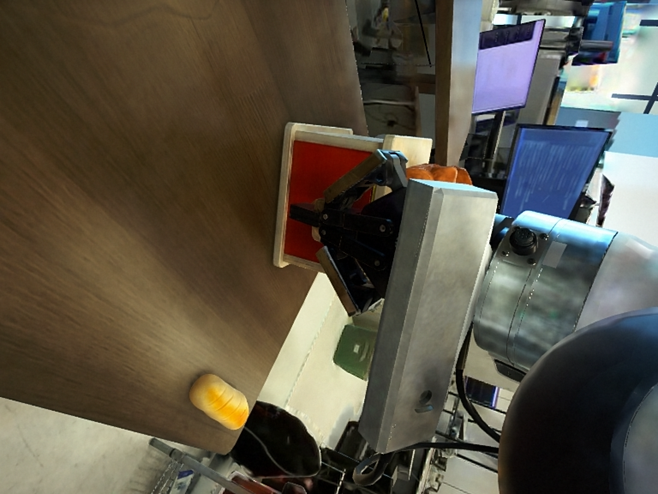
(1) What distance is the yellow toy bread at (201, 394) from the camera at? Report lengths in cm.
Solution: ~34.2 centimeters
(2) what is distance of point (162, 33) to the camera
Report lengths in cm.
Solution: ~24.4 centimeters
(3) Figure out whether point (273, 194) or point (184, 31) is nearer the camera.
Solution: point (184, 31)
